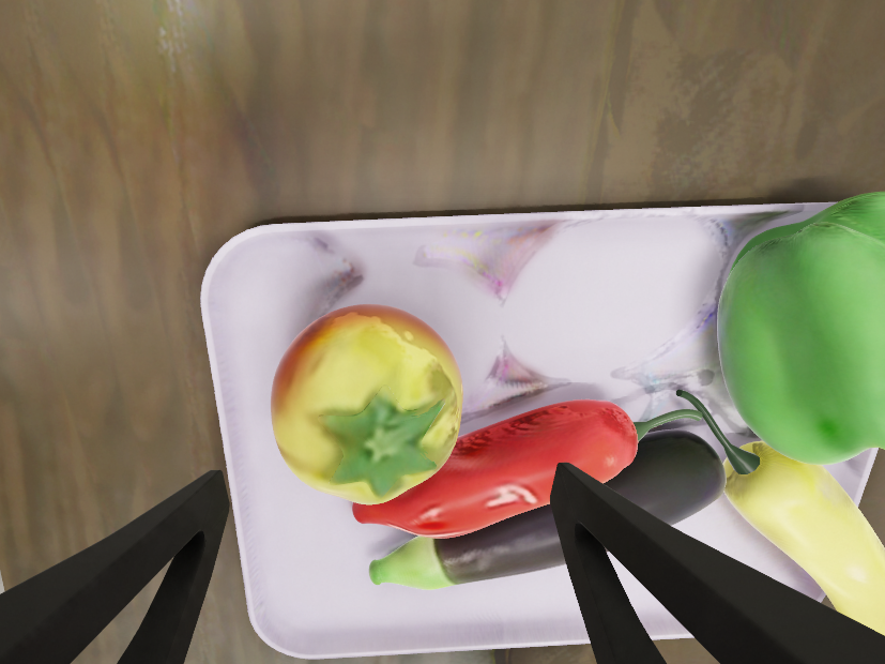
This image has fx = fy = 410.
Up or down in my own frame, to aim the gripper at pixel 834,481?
down
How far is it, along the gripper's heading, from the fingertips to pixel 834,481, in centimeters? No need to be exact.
roughly 5 cm
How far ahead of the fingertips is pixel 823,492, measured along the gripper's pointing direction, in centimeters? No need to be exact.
roughly 4 cm
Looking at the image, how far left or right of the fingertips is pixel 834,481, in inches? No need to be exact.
right: 7 in
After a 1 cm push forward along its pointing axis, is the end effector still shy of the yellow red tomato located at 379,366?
yep
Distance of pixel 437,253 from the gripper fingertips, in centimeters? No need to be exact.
roughly 10 cm
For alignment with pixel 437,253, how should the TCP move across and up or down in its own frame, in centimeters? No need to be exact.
right: 2 cm, up: 4 cm
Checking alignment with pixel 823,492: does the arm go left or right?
right
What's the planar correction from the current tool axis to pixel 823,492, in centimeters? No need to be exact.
right: 18 cm, down: 5 cm
